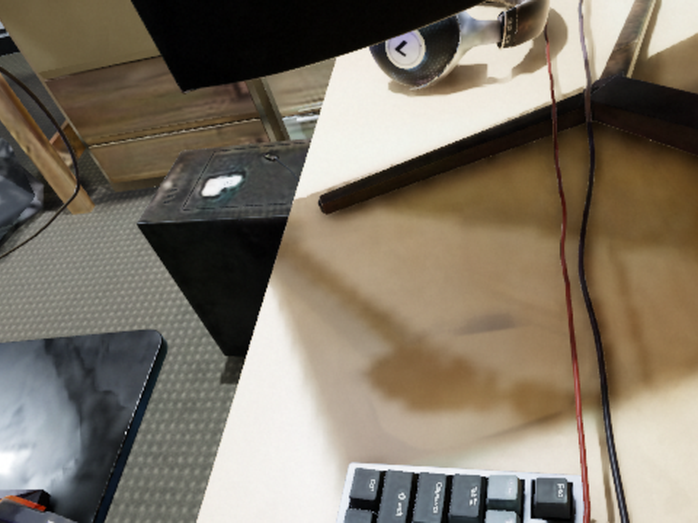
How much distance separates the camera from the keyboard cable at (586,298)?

Close to 16.9 inches.

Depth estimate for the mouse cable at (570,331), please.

The depth is 15.1 inches.

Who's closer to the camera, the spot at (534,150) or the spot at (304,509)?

Looks like the spot at (304,509).

